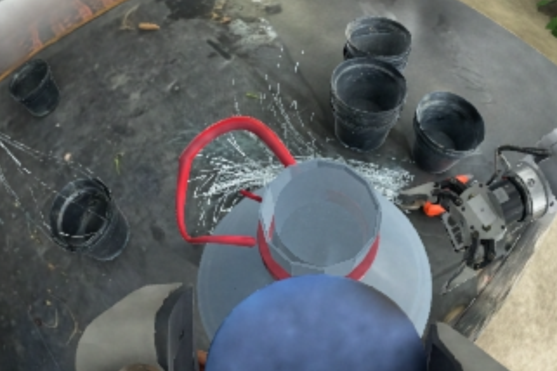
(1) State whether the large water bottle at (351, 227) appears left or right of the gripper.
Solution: right
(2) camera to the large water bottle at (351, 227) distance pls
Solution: roughly 154 mm
